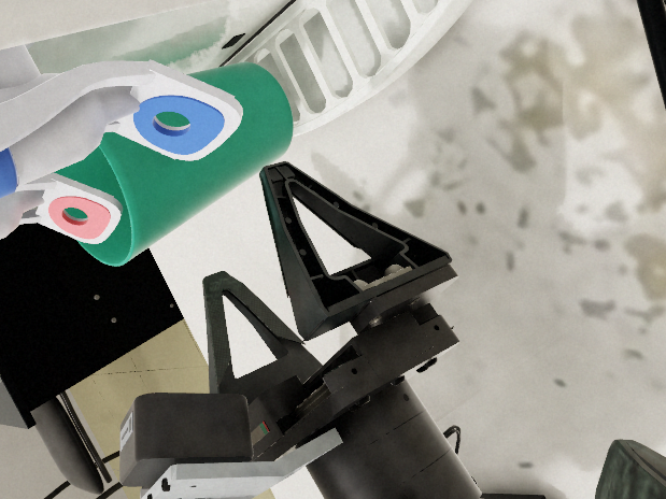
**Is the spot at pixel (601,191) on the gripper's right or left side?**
right

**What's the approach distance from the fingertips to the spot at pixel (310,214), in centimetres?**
30.2 cm

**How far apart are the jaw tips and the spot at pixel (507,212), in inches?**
9.5 in

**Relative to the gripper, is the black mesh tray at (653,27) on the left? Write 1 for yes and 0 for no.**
0

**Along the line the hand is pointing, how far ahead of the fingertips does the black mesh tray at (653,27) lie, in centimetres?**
14.3 cm

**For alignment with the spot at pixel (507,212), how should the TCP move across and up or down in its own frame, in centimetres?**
right 10.4 cm / down 4.4 cm

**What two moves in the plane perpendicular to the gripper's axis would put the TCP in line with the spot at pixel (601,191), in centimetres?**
right 13.1 cm / down 2.3 cm

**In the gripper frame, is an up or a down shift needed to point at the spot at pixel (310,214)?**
down

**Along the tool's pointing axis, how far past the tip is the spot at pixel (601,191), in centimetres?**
18.5 cm

